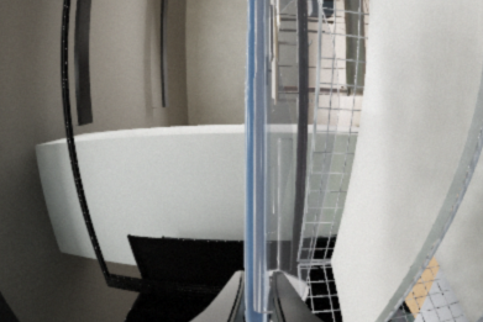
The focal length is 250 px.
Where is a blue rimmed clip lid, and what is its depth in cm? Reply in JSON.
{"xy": [292, 70], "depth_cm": 7.2}
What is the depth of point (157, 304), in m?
1.262
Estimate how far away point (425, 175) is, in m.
0.132
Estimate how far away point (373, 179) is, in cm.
21.3
